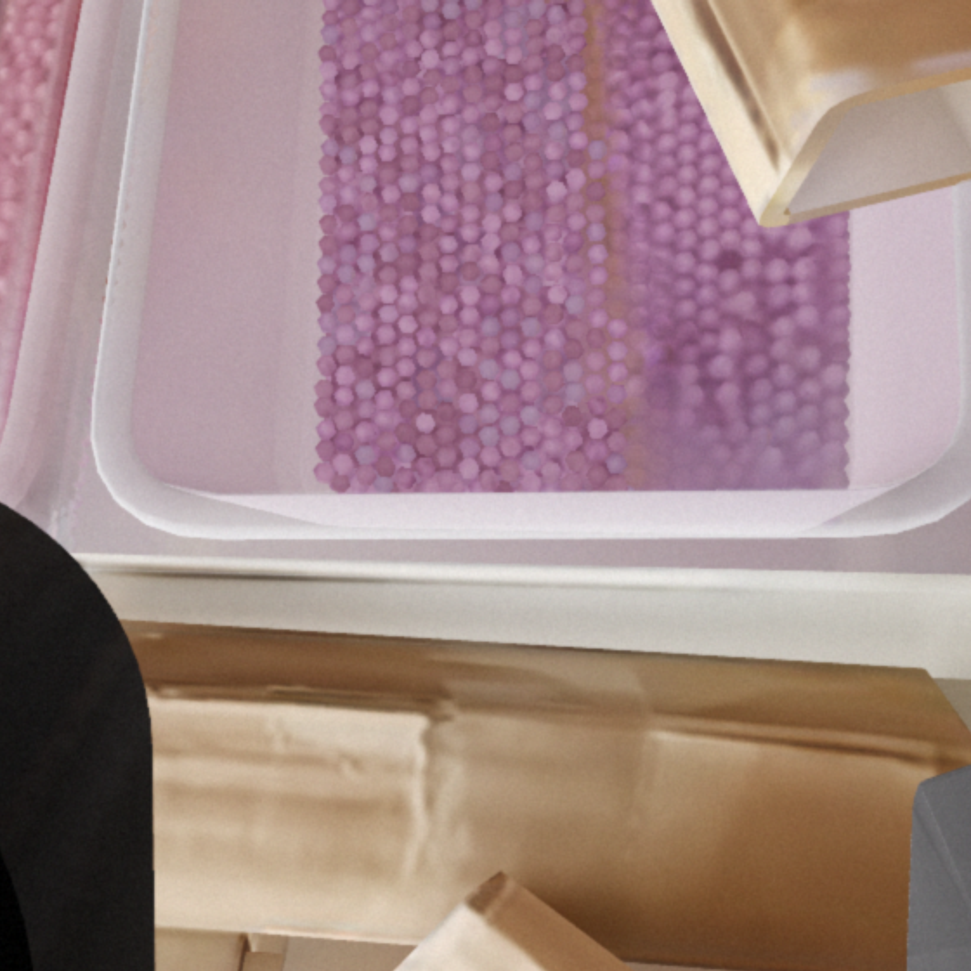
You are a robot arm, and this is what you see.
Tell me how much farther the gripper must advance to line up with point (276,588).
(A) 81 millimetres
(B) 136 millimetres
B
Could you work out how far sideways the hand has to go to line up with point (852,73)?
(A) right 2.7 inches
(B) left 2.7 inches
A
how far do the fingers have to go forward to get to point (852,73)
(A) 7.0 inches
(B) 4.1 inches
B
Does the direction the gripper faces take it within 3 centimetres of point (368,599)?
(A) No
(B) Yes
B
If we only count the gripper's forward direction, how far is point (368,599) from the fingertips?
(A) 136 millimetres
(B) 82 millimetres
A
